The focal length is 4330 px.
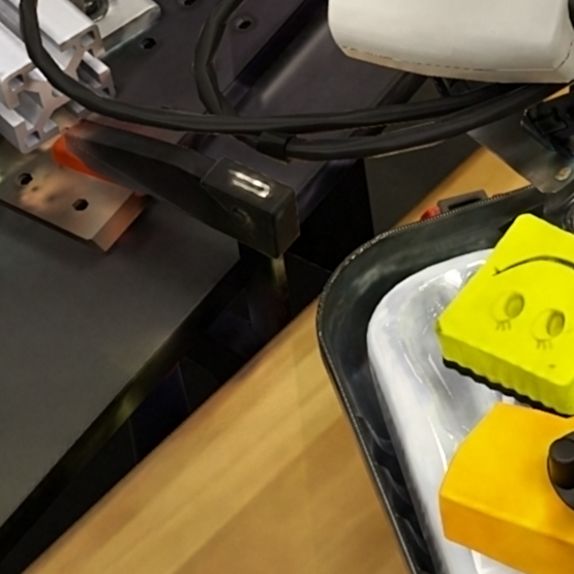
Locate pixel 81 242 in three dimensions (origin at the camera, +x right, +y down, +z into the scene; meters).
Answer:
(-0.074, -0.016, 1.562)

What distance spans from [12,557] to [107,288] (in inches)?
23.70

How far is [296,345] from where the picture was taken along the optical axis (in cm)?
153.6

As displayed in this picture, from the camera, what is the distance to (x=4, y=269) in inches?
61.57

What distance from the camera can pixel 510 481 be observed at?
1.25m

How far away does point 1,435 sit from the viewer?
1.51 metres

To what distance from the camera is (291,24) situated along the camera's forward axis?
1610 mm

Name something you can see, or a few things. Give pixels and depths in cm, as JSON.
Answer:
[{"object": "yellow toy tape measure", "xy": [496, 496], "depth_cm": 124.4}]

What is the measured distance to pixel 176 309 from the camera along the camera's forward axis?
1.54 m

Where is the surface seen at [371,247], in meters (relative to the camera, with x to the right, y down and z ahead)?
(0.027, -0.012, 1.360)

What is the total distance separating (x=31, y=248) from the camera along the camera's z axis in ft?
5.15

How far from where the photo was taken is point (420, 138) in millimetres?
1051
